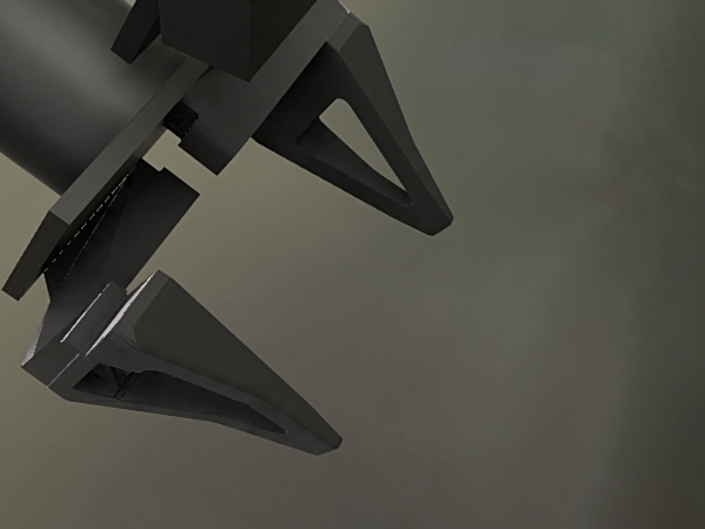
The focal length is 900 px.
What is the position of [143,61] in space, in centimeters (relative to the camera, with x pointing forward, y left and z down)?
(25.1, 5.8, -5.6)

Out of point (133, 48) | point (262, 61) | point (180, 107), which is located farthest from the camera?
point (180, 107)

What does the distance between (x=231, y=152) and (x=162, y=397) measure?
73 millimetres

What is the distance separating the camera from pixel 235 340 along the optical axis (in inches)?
9.46

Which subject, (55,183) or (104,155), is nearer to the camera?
(104,155)

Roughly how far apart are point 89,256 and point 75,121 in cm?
4.7

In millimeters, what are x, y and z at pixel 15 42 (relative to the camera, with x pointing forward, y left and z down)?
(240, 88, -58)

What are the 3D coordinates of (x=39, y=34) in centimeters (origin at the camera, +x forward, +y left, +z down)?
(24.1, 8.2, -6.1)

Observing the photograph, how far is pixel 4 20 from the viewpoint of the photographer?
0.24 m

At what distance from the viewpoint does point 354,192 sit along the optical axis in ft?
1.08

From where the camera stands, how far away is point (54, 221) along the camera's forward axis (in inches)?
8.88

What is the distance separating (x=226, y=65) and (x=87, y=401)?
0.391 feet

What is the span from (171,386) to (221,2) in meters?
0.13

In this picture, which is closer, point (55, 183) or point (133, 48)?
point (133, 48)

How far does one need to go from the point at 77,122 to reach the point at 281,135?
9.3cm

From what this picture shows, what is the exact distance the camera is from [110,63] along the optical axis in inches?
9.70

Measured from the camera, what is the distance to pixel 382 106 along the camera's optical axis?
293 mm

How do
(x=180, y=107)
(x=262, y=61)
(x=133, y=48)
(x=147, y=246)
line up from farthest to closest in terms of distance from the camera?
(x=147, y=246) → (x=180, y=107) → (x=133, y=48) → (x=262, y=61)

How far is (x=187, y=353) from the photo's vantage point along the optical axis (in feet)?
0.75

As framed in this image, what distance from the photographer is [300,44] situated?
0.905ft

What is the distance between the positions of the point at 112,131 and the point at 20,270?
47mm

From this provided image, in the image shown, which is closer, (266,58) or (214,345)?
(266,58)

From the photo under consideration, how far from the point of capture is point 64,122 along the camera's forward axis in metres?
0.25
